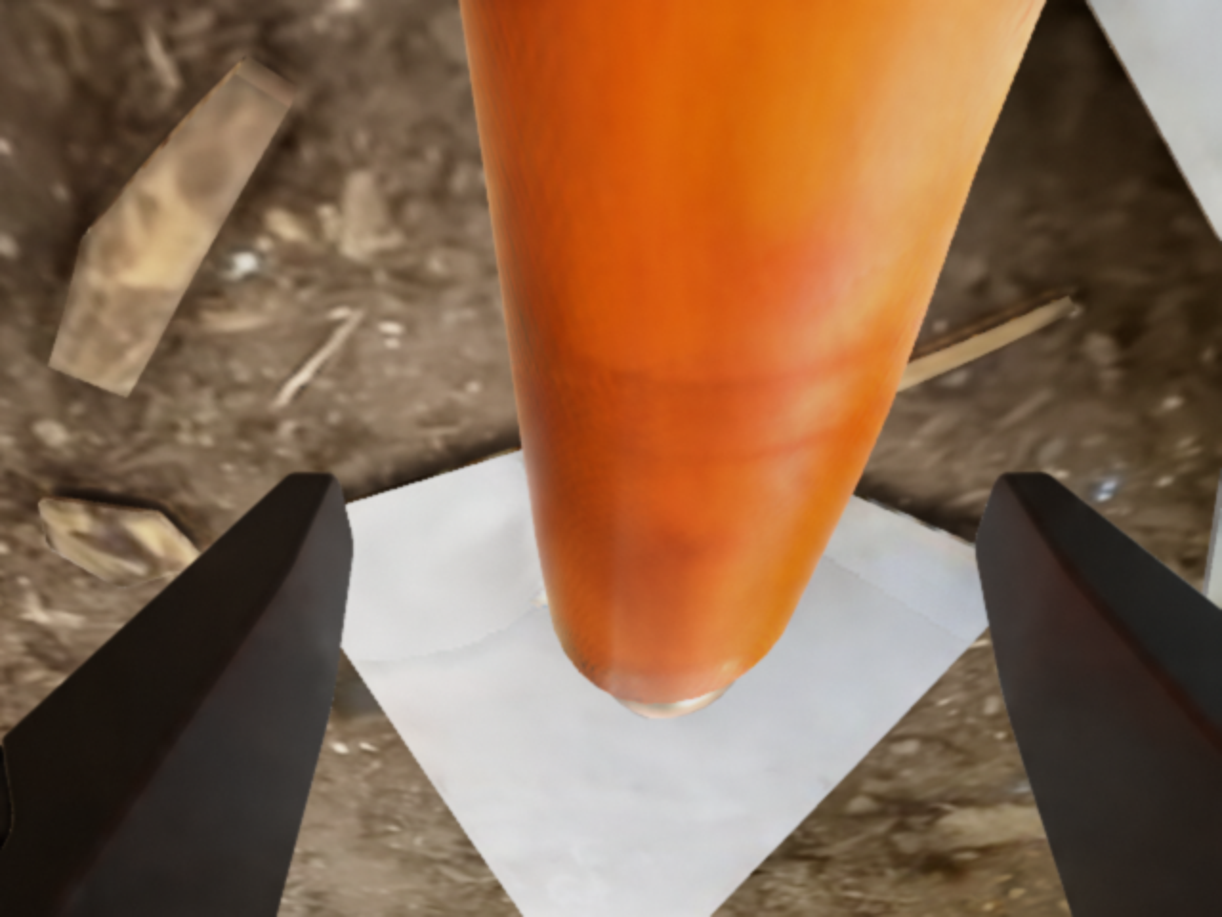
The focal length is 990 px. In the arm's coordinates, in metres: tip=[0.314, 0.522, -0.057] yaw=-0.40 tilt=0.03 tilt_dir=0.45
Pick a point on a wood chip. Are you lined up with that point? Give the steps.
Wood chip: pixel (121, 535)
Going straight down, the gripper lands at: (658, 444)
Offset right in the image ≈ -0.087 m
Offset up in the image ≈ -0.054 m
Image right, in the arm's axes = (cos(yaw), sin(yaw)) = (cos(-0.40), sin(-0.40)) = (0.921, -0.389)
Image up, in the arm's axes = (-sin(yaw), cos(yaw)) = (0.389, 0.921)
Move = offset right × image right + offset up × image up = -0.087 × (0.921, -0.389) + (-0.054) × (0.389, 0.921) = (-0.101, -0.016) m
New position = tip + move = (0.314, 0.522) + (-0.101, -0.016) = (0.213, 0.506) m
Distance to move = √((-0.101)² + (-0.016)²) = 0.102 m
Lined up (within 0.02 m)? 0.102 ≥ 0.02, so no
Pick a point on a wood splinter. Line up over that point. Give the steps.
Wood splinter: pixel (1003, 337)
Going straight down, the gripper lands at: (658, 444)
Offset right in the image ≈ 0.051 m
Offset up in the image ≈ -0.012 m, ignoring height (the point only appears above the landing spot because of the viewpoint)
Image right, in the arm's axes = (cos(yaw), sin(yaw)) = (cos(-0.40), sin(-0.40)) = (0.921, -0.389)
Image up, in the arm's axes = (-sin(yaw), cos(yaw)) = (0.389, 0.921)
Move = offset right × image right + offset up × image up = 0.051 × (0.921, -0.389) + (-0.012) × (0.389, 0.921) = (0.042, -0.031) m
New position = tip + move = (0.314, 0.522) + (0.042, -0.031) = (0.356, 0.491) m
Distance to move = √(0.042² + (-0.031)²) = 0.052 m
Lined up before moving (within 0.02 m)? 0.052 ≥ 0.02, so no
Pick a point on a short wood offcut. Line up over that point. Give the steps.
Short wood offcut: pixel (170, 195)
Going straight down, the gripper lands at: (658, 444)
Offset right in the image ≈ -0.058 m
Offset up in the image ≈ 0.010 m
Image right, in the arm's axes = (cos(yaw), sin(yaw)) = (cos(-0.40), sin(-0.40)) = (0.921, -0.389)
Image up, in the arm's axes = (-sin(yaw), cos(yaw)) = (0.389, 0.921)
Move = offset right × image right + offset up × image up = -0.058 × (0.921, -0.389) + 0.010 × (0.389, 0.921) = (-0.050, 0.032) m
New position = tip + move = (0.314, 0.522) + (-0.050, 0.032) = (0.264, 0.554) m
Distance to move = √((-0.050)² + 0.032²) = 0.059 m
Lined up before moving (within 0.02 m)? 0.059 ≥ 0.02, so no
